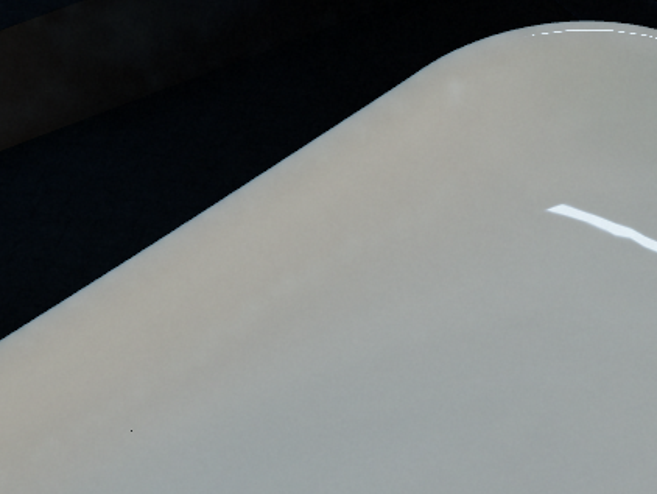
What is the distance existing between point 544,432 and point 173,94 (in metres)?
0.412

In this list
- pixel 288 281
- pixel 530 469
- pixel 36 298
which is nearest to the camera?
pixel 530 469

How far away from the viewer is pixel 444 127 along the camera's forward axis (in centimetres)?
41.4

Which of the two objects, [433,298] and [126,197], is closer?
[433,298]

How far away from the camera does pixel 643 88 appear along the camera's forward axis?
1.347 ft

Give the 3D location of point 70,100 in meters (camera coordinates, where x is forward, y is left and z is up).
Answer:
(0.777, 0.071, 0.040)

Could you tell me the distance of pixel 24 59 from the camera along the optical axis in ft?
2.528

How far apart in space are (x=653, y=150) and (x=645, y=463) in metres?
0.052

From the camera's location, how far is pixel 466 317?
40.3 centimetres

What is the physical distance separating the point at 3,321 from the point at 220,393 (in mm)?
319

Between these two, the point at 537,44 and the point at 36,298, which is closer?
the point at 537,44

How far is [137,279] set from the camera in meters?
0.403

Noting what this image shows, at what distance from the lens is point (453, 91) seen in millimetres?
415

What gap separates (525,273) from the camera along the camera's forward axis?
1.332 feet

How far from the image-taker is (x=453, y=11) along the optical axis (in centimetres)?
81.2

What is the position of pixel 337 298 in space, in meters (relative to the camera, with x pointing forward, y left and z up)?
(0.407, -0.001, -0.007)

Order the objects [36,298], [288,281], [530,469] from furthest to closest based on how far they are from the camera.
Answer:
1. [36,298]
2. [288,281]
3. [530,469]

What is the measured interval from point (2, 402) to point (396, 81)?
1.320 ft

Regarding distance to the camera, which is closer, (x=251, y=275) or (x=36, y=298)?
(x=251, y=275)

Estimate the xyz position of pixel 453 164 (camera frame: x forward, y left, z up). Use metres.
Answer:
(0.413, -0.018, 0.012)

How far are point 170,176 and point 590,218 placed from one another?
35.8 centimetres

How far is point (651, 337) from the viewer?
39.6 centimetres

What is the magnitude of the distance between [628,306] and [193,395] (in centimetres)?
6.3
